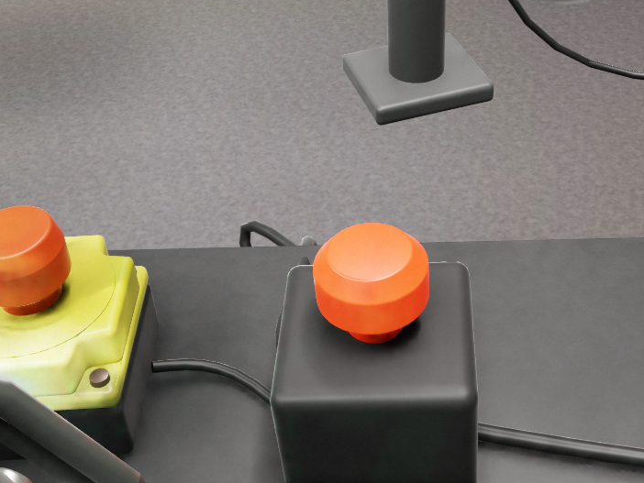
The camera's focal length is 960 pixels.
**Which is the closer of the two, the stop button near <374, 420> or the point at <214, 397>?**
stop button near <374, 420>

**Find the distance between the point at <255, 214> and the camera. (in m) No need to be exact.**
1.82

**Depth to the point at <29, 351>, please. (in m) No need to be exact.**
0.34

**In the actual world, the point at <29, 351> is how far from the stop button near <374, 420>? (in m) No need to be exact.**
0.12

**Estimate the camera's range to the point at <601, 453>. (in m) No need to be exact.**
0.34

